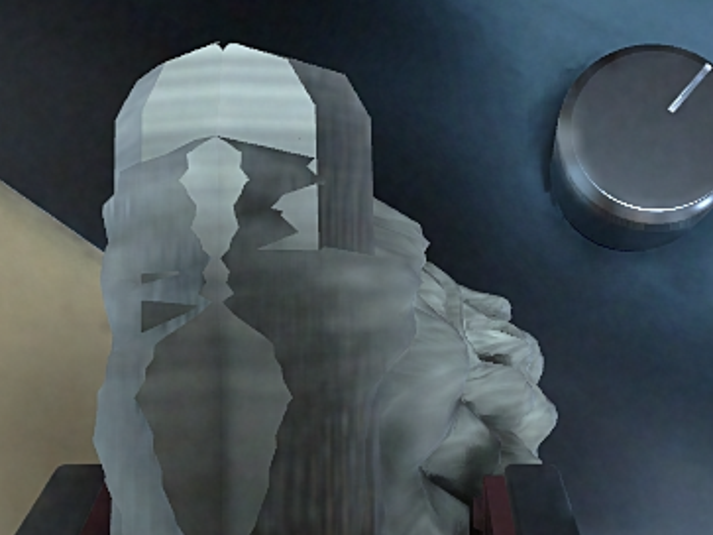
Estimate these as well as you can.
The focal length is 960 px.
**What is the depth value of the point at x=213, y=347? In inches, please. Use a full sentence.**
The distance from the camera to the point at x=213, y=347 is 2.7 in.

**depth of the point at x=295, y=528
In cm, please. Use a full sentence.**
The estimated depth of the point at x=295, y=528 from the camera is 6.9 cm.

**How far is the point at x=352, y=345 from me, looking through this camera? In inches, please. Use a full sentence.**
Seen from the camera, the point at x=352, y=345 lies at a depth of 2.7 in.

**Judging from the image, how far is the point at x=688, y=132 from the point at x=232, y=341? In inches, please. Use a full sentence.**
In the real scene, the point at x=688, y=132 and the point at x=232, y=341 are separated by 5.8 in, point to point.

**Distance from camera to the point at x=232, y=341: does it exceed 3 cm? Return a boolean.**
True

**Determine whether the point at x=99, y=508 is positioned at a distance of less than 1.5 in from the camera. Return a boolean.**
False

